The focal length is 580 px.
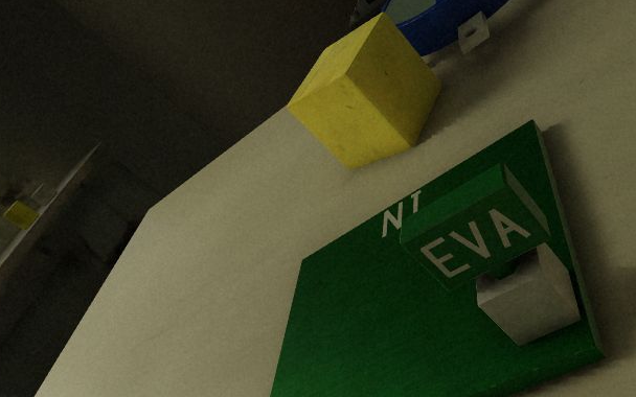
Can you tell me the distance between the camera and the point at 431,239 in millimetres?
160

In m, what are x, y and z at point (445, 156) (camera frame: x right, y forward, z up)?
(0.070, 0.312, 0.023)

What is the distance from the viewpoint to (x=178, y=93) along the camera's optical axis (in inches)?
76.77

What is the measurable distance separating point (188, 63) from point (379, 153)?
5.933 ft

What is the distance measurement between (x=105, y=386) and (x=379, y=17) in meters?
0.334

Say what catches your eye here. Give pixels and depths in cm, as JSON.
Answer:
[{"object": "green tag", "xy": [512, 222], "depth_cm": 15.2}, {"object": "yellow cube", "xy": [370, 118], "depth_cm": 34.3}]

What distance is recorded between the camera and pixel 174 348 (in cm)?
40.5

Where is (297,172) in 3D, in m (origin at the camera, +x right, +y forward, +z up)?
(-0.015, 0.465, 0.020)

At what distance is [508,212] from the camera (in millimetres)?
151

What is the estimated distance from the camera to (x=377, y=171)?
1.184 feet

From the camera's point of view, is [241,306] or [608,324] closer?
[608,324]

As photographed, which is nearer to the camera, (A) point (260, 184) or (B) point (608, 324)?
(B) point (608, 324)

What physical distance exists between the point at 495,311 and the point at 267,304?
201 mm

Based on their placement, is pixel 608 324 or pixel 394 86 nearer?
pixel 608 324

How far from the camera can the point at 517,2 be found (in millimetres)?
381

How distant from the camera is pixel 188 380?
35.4cm

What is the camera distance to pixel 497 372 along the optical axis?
0.571 ft

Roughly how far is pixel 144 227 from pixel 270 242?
0.357m
